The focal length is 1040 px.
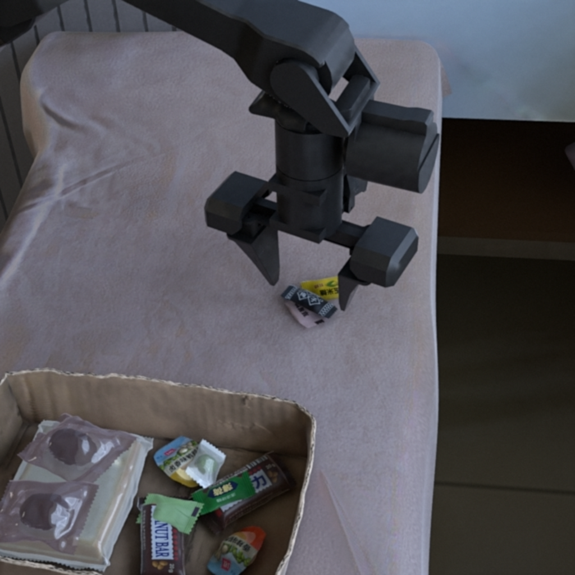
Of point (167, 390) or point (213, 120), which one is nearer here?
point (167, 390)

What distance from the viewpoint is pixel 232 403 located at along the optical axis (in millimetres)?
838

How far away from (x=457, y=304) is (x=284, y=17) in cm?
128.9

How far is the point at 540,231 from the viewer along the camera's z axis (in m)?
1.564

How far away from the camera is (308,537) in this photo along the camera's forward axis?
803 millimetres

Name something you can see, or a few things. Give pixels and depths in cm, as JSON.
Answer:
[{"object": "egg snack pack", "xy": [232, 547], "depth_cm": 77.1}, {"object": "brown chocolate bar", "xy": [271, 484], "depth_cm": 81.4}, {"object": "black candy", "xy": [293, 296], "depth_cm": 98.3}, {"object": "light green candy", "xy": [183, 512], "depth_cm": 79.2}]

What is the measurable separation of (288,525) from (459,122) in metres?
1.123

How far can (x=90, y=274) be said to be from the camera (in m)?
1.038

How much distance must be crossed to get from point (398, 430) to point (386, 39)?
2.143 ft

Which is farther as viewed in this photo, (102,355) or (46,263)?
(46,263)

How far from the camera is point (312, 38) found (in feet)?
2.546

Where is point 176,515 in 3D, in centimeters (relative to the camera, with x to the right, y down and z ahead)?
(-8.4, 17.2, 78.9)

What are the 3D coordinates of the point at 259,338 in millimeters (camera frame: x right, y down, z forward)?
(-26, 47, 963)

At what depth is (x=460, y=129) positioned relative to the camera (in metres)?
1.765

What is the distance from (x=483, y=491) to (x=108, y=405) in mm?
979

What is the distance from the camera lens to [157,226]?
3.581ft

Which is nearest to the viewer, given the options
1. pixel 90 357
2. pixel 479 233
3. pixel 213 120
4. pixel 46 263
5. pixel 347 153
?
pixel 347 153

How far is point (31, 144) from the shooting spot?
131.7 centimetres
